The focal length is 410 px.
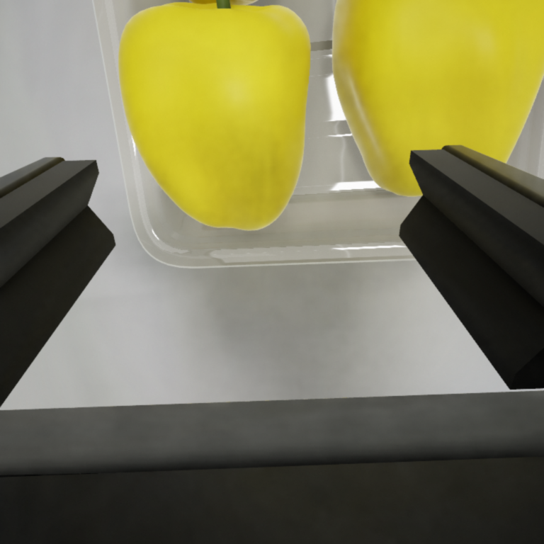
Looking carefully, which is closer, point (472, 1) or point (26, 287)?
point (26, 287)

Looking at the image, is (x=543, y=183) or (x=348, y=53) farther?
(x=348, y=53)

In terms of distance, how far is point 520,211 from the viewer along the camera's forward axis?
6.0 centimetres

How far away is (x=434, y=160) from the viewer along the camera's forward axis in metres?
0.086

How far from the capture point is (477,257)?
73 millimetres

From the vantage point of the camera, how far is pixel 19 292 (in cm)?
6.8

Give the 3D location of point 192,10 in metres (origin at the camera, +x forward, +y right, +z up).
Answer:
(0.129, -0.025, 0.082)

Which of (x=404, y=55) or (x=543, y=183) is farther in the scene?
(x=404, y=55)

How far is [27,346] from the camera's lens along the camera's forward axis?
2.55 inches

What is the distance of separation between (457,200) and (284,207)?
98 millimetres

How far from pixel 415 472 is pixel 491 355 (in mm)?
47

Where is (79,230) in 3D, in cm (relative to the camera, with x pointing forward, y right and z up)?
(9.1, -4.3, 0.9)

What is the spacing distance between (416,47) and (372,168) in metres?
0.057

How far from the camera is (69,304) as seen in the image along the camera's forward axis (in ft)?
0.258

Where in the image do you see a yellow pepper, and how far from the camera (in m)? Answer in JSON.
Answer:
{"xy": [223, 86], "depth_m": 0.126}

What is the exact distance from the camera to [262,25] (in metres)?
0.127

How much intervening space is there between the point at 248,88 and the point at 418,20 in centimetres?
5.3

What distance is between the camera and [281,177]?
0.150 m
